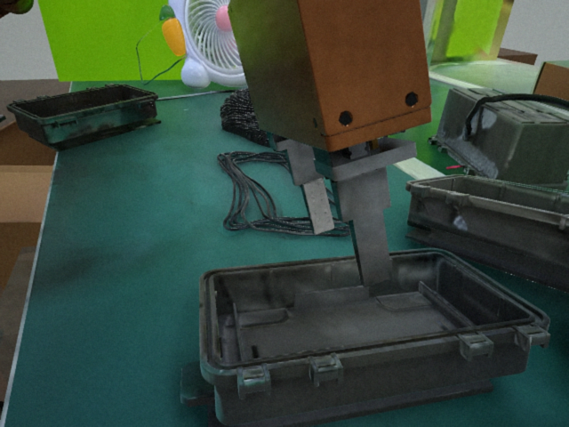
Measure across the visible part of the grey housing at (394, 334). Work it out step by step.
Real size ~ 17.6 cm
Edges: (200, 353), (550, 319)
Size in the image = sqrt((550 - 200)**2 + (353 - 319)**2) = 352 px
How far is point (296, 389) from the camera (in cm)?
17.1
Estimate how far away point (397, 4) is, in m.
0.130
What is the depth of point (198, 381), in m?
0.206
